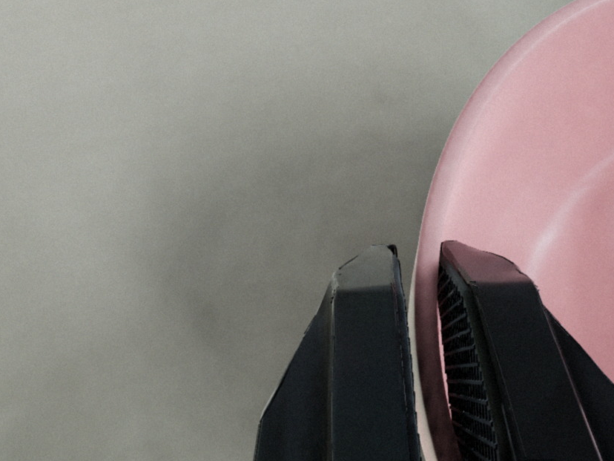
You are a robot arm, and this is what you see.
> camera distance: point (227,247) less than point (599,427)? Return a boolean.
false
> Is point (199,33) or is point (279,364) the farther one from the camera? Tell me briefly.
In this photo, of point (199,33) and point (279,364), the more distant one is point (199,33).
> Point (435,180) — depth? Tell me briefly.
Point (435,180) appears at a camera distance of 93mm.
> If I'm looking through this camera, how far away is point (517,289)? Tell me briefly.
The range from the camera to point (517,289) is 72mm.
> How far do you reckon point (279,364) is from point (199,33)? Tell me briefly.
Point (279,364) and point (199,33) are 100mm apart.
